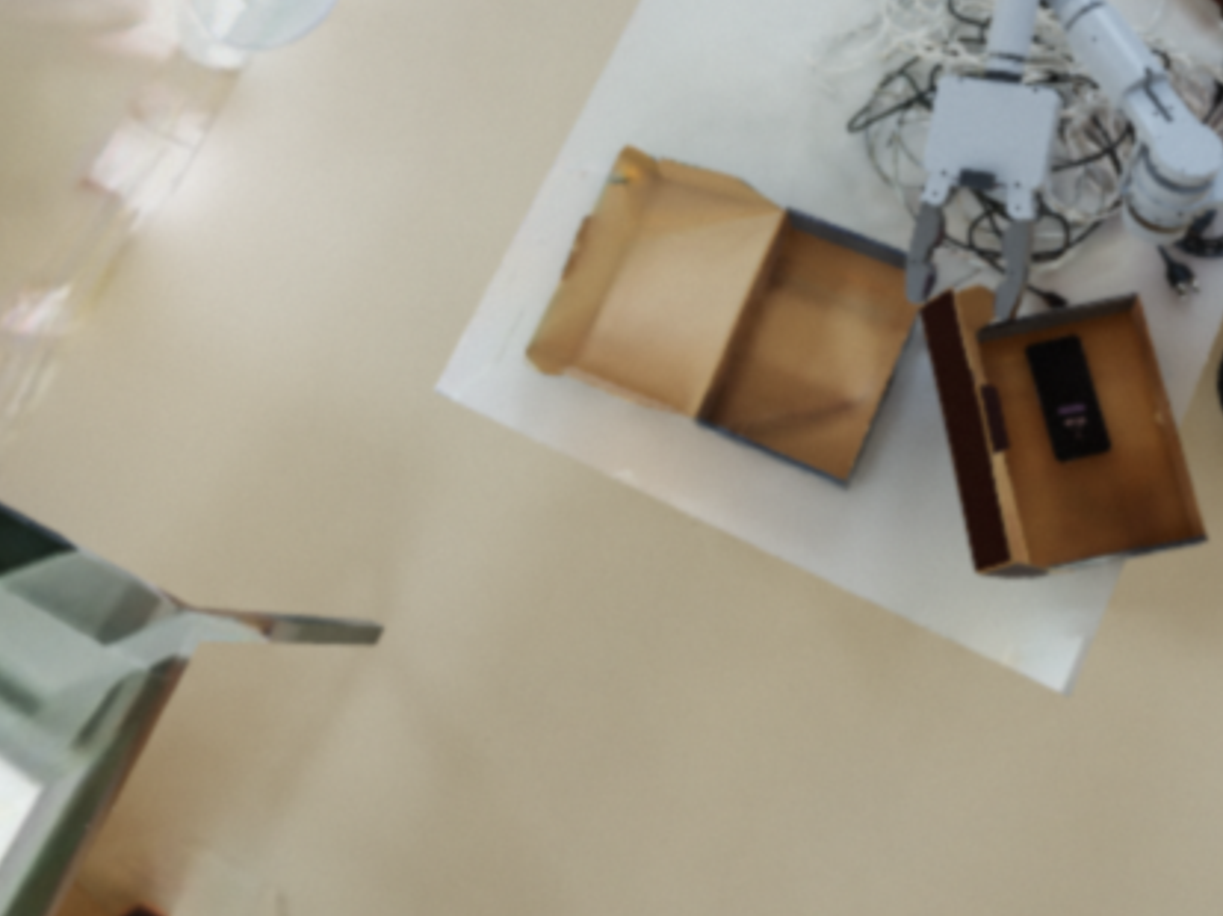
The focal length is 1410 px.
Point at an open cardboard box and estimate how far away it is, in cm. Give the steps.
Pixel: (1150, 483)
Edge pixels: (1039, 313), (1093, 566)
Apparent span = sqrt((1093 - 1039)^2 + (566 - 313)^2) = 259 px
Physical span ≈ 35.0 cm
Distance from the camera = focal length * physical span / apparent span = 1410 * 35.0 / 259 = 190.5 cm
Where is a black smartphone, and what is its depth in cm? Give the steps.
Pixel: (1079, 415)
Edge pixels: (1051, 340), (1084, 457)
Apparent span = sqrt((1084 - 1051)^2 + (457 - 340)^2) = 122 px
Physical span ≈ 17.0 cm
Distance from the camera = focal length * physical span / apparent span = 1410 * 17.0 / 122 = 196.5 cm
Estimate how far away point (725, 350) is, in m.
2.01
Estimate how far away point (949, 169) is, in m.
1.78
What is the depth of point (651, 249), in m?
2.13
